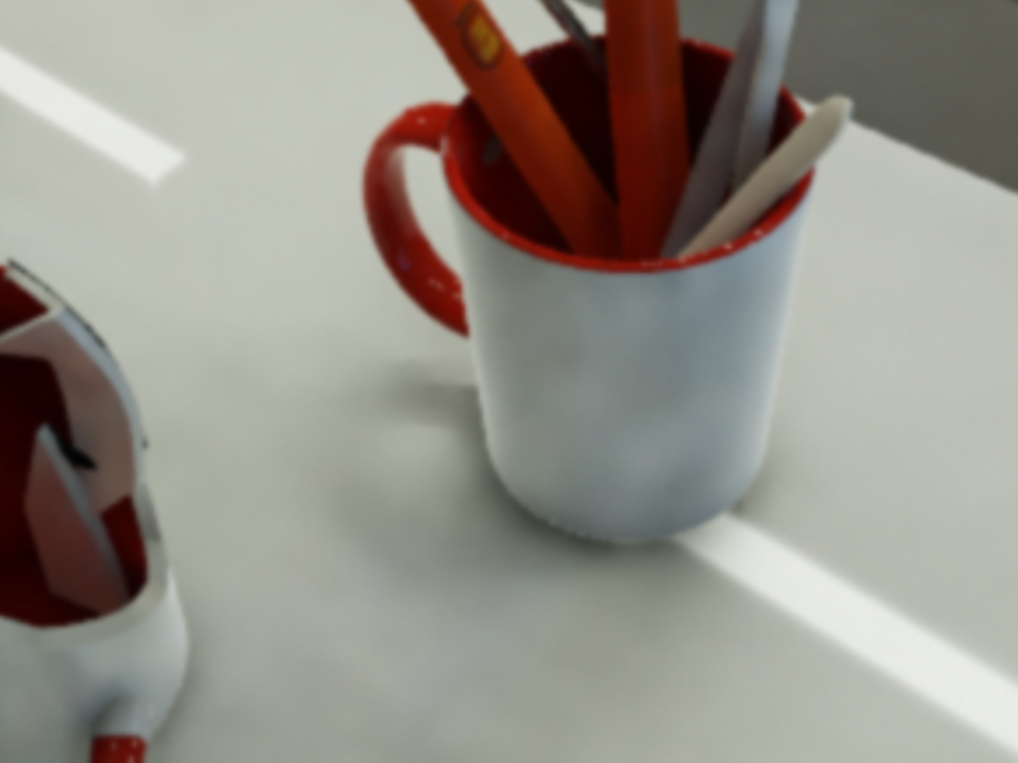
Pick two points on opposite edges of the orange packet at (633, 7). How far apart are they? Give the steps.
Actual size: about 1.9 cm
Endpoints: (605, 9), (677, 4)
Size in pixels = sqrt((677 - 605)^2 + (9 - 4)^2) = 72 px
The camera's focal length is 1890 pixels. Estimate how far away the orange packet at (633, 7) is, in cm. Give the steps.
Depth = focal length * actual size / size in pixels = 1890 * 1.9 / 72 = 49.9 cm
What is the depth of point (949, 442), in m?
0.525
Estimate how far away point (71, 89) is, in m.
0.684
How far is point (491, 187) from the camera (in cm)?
50.2
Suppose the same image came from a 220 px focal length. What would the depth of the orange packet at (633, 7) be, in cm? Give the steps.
Depth = focal length * actual size / size in pixels = 220 * 1.9 / 72 = 5.8 cm
